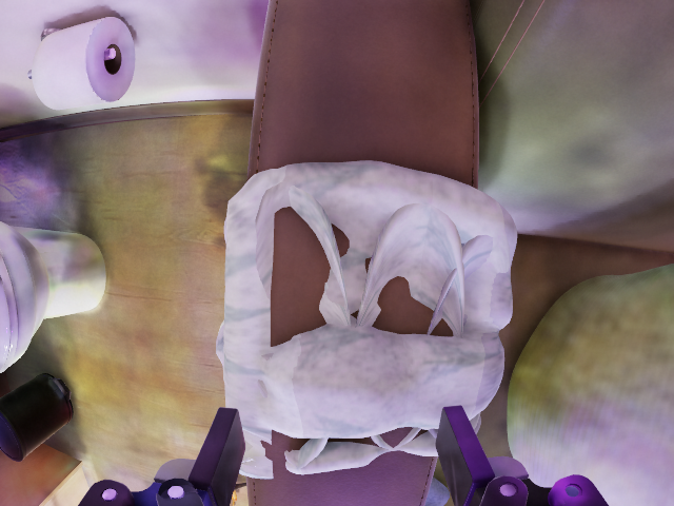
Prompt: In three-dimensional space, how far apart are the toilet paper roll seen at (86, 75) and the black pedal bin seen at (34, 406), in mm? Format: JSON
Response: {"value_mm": 1052}

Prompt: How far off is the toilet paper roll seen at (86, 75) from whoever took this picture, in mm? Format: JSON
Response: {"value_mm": 294}

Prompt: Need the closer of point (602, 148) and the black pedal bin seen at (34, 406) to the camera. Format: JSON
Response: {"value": "point (602, 148)"}

